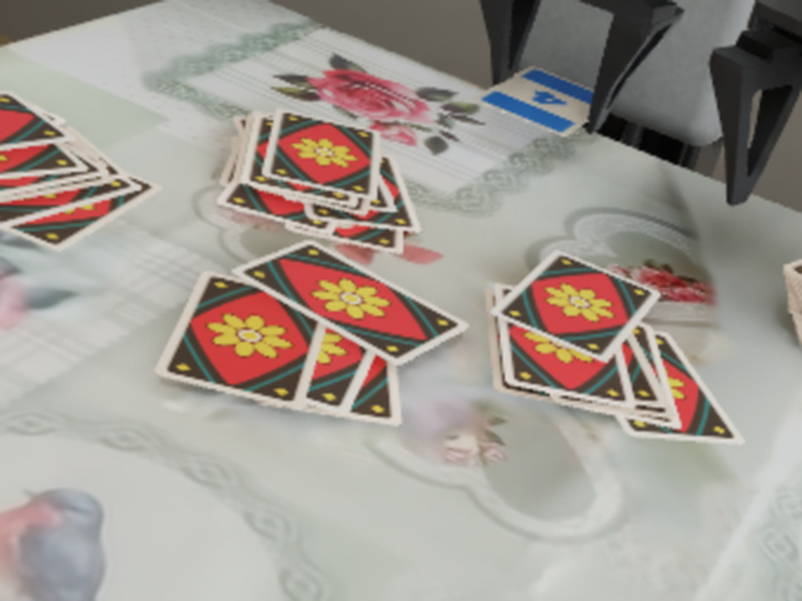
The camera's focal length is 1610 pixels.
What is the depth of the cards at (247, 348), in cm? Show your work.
Physical size ~ 7.4 cm
Edge pixels: (182, 318), (353, 398)
Apparent size = sqrt((353 - 182)**2 + (398 - 318)**2) = 189 px
Depth = focal length * physical size / apparent size = 1610 * 7.4 / 189 = 63.0 cm
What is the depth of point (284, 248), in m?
0.699
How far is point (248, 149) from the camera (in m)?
0.765
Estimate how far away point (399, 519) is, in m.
0.539
